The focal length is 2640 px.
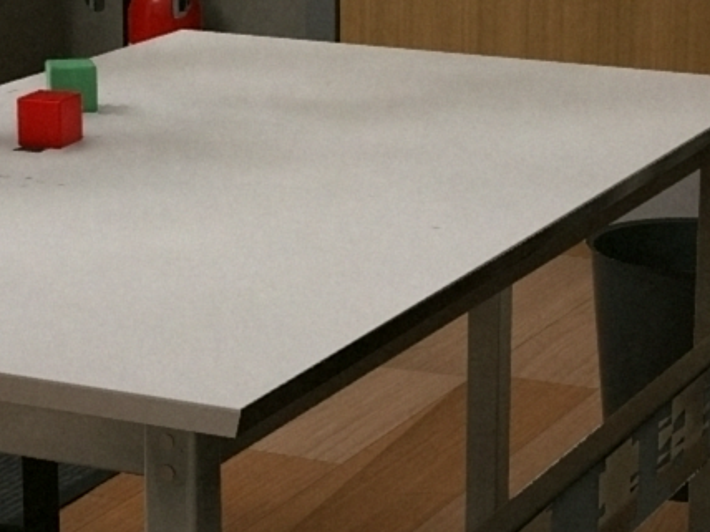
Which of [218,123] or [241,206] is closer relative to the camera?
[241,206]

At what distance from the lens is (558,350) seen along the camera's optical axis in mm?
4131

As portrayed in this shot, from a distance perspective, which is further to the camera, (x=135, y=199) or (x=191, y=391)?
(x=135, y=199)

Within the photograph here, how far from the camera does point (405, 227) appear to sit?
7.230 ft

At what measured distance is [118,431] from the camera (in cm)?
180.8

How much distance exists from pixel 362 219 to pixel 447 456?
1.442 meters

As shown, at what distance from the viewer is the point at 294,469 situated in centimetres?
357.5

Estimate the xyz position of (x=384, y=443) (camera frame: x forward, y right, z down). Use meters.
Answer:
(3.684, 0.040, 0.247)

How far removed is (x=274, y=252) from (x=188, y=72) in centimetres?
79.7

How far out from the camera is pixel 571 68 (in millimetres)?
2911

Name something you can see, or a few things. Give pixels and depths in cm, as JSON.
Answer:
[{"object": "red block", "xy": [47, 116], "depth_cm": 248.9}]

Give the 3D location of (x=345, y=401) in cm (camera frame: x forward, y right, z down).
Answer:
(386.6, -1.3, 19.9)

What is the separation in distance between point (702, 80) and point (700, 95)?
8.5 centimetres

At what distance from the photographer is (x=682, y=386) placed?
261.9cm

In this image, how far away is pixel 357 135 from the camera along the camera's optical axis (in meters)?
2.565

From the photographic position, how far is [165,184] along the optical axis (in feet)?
7.726

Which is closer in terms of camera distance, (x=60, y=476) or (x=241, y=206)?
(x=241, y=206)

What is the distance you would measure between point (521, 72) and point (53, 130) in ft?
2.039
